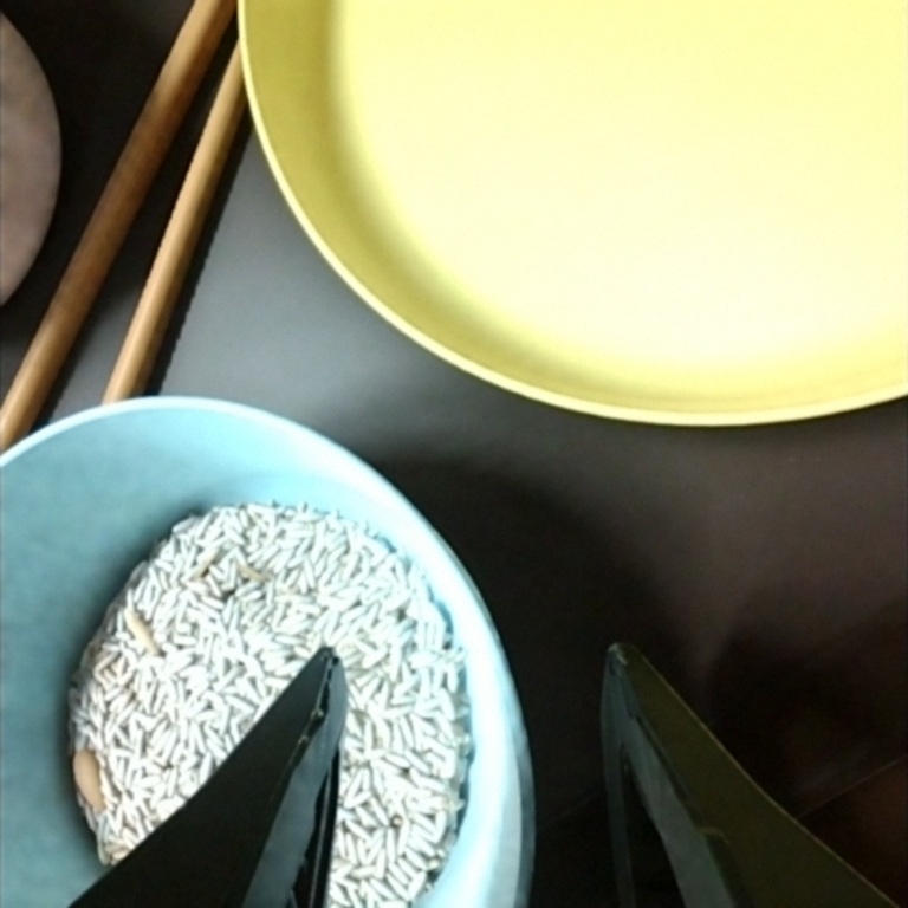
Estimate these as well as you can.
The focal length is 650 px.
sideways move needed to align with the white food at <239, 669>? (Unit: centimetres) Roughly is fine. Count right as positive.
Answer:
-5
left or right of the gripper, the wooden chopstick at <89, 278>?
Answer:
left
How far left or right should I steer the arm to line up with the spot at <779, 46>? (Unit: centimetres) Roughly is fine. Positive means right.
Answer:
6
